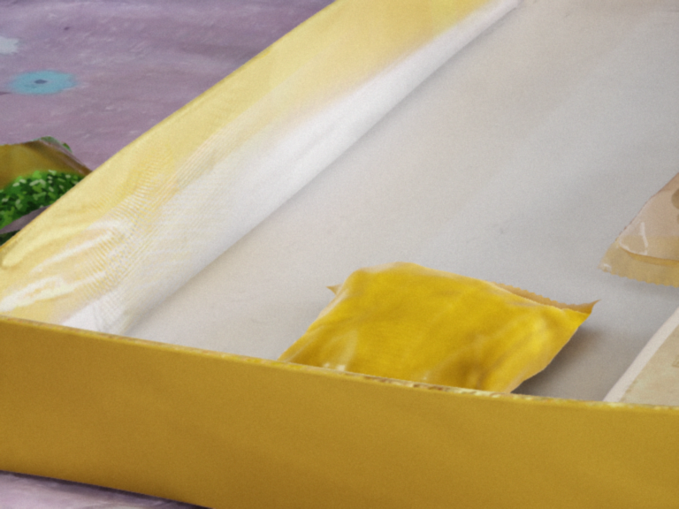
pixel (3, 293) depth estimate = 19.6 inches
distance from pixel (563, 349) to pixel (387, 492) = 3.4 inches
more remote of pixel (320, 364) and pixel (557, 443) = Pixel (320, 364)
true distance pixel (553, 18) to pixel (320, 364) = 10.4 inches
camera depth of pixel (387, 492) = 17.1 inches
